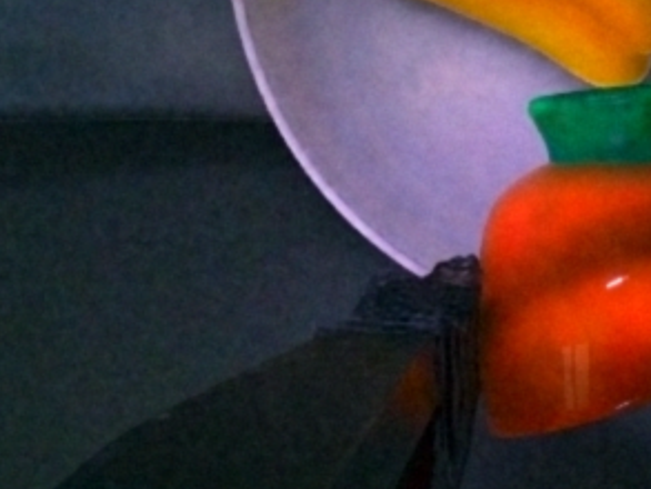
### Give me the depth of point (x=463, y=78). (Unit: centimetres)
~20.1 centimeters.

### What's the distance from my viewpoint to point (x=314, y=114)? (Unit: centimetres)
~19.2 centimeters.

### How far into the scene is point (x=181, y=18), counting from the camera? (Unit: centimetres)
~18.3 centimeters.

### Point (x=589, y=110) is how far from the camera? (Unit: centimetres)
~13.0 centimeters.

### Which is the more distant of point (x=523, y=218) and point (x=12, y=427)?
Point (x=12, y=427).

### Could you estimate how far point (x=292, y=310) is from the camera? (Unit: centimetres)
~21.1 centimeters.

